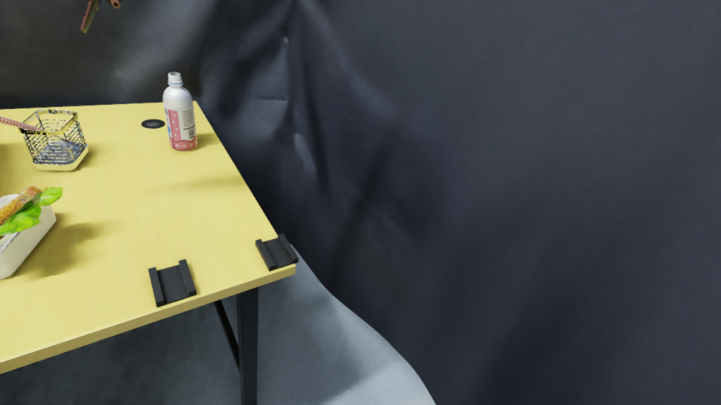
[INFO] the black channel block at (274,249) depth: 69 centimetres.
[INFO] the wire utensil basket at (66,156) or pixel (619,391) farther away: The wire utensil basket at (66,156).
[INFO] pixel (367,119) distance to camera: 102 centimetres.
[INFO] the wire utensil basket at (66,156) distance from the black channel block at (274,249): 54 centimetres.
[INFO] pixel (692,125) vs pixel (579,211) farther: Pixel (579,211).
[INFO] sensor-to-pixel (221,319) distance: 115 centimetres.
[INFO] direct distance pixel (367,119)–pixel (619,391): 83 centimetres.
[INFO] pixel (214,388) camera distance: 115 centimetres.
